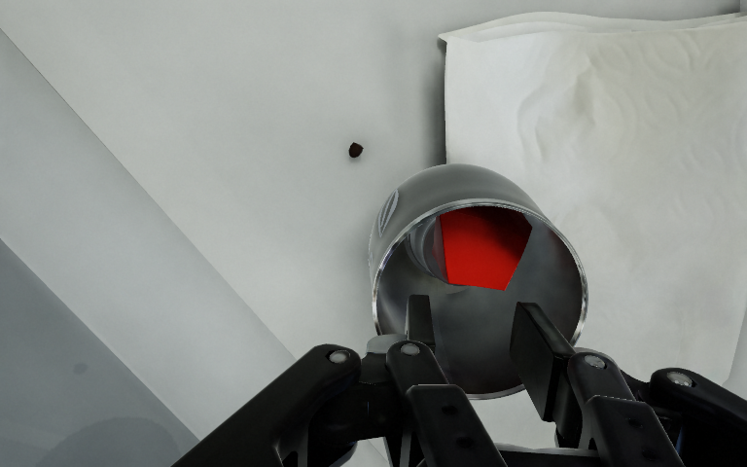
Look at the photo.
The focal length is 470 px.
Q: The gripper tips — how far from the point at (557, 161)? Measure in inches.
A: 5.5
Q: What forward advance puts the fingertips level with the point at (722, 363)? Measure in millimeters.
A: 106
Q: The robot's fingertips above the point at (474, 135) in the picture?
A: No.
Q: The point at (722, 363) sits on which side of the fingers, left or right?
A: right
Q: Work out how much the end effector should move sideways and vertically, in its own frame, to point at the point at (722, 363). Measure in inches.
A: right by 6.8, down by 3.1
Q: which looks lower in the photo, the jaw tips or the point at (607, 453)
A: The point at (607, 453).
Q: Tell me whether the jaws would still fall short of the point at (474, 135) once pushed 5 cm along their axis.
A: Yes.
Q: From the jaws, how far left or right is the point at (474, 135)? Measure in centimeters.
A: right by 1.7
